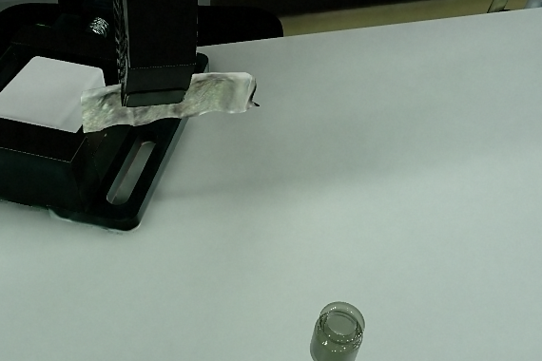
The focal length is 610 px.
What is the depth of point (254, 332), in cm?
29.4
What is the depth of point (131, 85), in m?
0.243
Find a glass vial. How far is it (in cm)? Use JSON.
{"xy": [336, 346], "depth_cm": 26.7}
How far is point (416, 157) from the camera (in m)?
0.373
